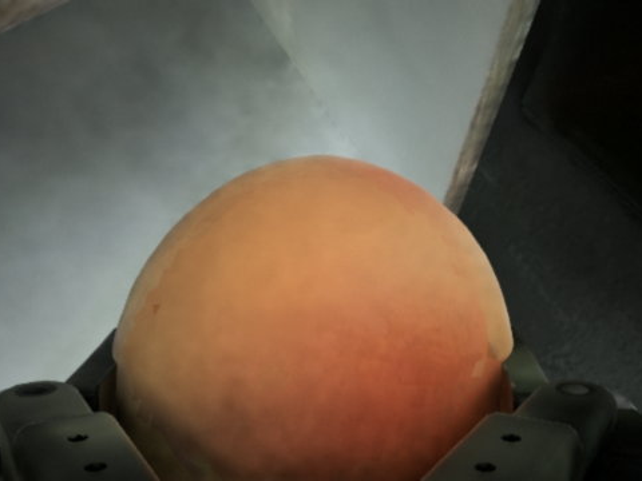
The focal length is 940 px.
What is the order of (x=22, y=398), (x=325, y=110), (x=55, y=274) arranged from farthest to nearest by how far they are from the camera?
(x=325, y=110) > (x=55, y=274) > (x=22, y=398)

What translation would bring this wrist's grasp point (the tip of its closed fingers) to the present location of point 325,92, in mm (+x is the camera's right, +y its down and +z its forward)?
(3, -99, 278)

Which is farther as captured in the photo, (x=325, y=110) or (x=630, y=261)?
(x=630, y=261)

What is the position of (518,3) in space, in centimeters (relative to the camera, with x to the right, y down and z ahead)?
(5.6, -6.7, 26.4)

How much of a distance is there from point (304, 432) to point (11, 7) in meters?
0.084

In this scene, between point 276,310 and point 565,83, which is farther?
point 565,83

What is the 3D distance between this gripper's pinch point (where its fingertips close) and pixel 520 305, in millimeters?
855

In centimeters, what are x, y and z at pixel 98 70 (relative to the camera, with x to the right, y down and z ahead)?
(-11.4, -8.8, 48.7)

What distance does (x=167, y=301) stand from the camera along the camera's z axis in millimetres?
150

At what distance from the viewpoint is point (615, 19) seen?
860 millimetres

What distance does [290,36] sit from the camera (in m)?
0.470

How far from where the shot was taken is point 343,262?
0.477 ft

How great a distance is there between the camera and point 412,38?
13.21 inches

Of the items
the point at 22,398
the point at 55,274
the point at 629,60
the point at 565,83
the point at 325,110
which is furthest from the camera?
the point at 565,83

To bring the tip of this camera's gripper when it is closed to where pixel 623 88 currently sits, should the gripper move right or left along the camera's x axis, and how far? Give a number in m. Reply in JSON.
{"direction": "right", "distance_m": 0.299}

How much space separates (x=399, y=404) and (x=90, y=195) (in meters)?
0.348

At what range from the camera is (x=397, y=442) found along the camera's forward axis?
5.61 inches

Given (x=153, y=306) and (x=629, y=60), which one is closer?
(x=153, y=306)

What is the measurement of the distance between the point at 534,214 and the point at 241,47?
0.631 meters

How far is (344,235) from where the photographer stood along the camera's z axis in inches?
5.85

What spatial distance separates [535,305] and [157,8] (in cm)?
63.6

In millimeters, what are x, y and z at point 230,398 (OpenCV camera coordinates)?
(-13, 24, 140)

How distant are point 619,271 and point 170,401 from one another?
953 millimetres

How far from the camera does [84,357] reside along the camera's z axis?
1.423ft

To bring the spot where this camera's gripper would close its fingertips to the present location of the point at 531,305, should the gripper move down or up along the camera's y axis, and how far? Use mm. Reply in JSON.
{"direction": "down", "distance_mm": 45}

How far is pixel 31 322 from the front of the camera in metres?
0.439

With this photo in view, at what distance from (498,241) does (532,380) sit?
909 mm
